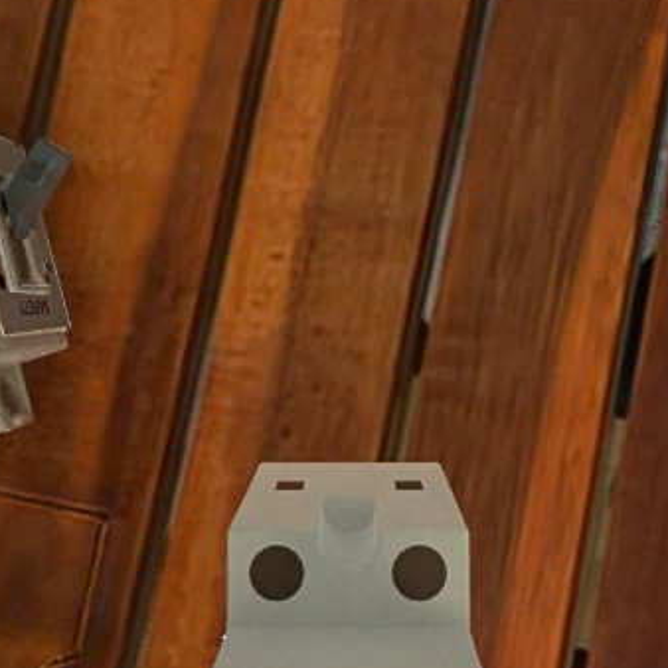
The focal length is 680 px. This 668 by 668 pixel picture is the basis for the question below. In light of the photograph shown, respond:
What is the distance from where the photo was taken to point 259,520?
105 mm

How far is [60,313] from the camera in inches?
6.33

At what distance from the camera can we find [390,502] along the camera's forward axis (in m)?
0.11

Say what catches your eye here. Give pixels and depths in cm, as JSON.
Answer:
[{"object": "white circuit breaker", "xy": [358, 566], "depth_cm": 10.2}]

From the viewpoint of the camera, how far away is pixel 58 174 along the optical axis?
0.15 metres
